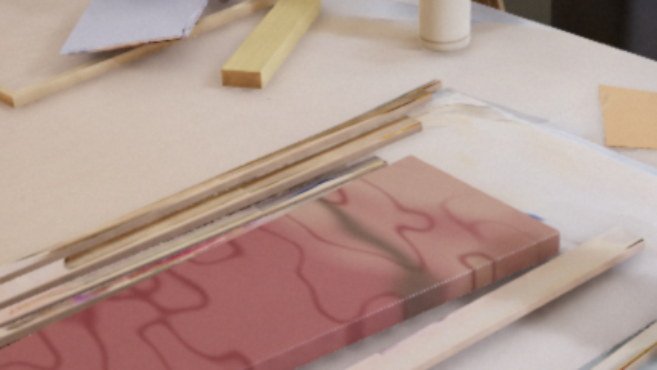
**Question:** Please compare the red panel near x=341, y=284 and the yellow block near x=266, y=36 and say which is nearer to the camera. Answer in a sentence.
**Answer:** The red panel is in front.

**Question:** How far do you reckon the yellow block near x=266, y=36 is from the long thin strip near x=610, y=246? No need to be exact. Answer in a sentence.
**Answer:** My estimate is 57 centimetres.

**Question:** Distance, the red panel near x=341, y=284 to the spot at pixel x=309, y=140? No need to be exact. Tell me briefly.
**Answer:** 28 centimetres

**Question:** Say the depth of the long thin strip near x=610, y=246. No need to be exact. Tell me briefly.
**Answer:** Close to 99 centimetres.

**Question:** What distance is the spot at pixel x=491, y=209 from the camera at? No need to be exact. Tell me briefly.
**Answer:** Roughly 103 centimetres from the viewpoint.

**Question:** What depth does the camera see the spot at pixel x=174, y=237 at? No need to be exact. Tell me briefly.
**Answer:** Somewhere near 106 centimetres.

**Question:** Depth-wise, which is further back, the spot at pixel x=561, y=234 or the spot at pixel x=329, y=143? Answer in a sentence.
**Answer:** The farther one is the spot at pixel x=329, y=143.

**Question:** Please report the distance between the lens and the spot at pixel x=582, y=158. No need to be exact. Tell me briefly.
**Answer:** Looks like 116 centimetres.

